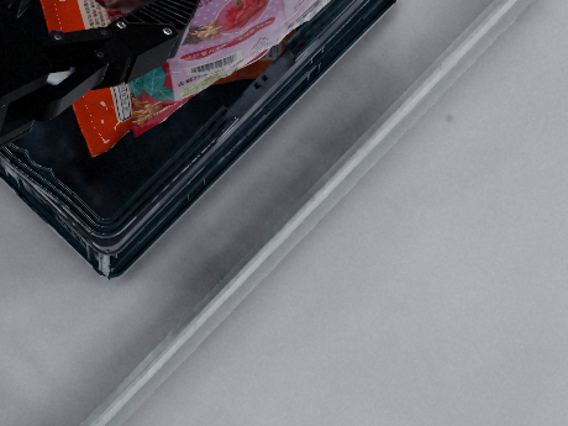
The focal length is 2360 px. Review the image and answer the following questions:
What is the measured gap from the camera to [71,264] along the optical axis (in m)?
1.67

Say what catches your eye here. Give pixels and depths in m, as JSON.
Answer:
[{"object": "white divider strip", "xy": [408, 110], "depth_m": 1.684}]

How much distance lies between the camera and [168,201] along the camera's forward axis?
61.03 inches

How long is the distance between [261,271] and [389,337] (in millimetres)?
102

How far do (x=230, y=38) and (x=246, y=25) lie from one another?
0.043 ft

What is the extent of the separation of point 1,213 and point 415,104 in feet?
1.00

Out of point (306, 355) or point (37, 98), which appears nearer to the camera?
point (37, 98)

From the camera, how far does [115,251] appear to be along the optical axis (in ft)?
5.06

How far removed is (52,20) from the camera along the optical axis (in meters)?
1.55

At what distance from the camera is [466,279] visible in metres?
1.68

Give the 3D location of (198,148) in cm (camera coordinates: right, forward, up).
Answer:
(-5.5, 152.3, 4.1)

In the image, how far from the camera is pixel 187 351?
166.0cm

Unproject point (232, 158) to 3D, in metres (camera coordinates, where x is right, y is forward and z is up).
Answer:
(-0.036, 1.680, 0.039)

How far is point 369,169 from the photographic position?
5.548 ft

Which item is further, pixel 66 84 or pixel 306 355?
pixel 306 355

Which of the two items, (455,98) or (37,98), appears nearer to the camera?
(37,98)

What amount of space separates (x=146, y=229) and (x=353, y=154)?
6.24 inches

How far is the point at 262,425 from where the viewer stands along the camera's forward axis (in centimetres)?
165.4
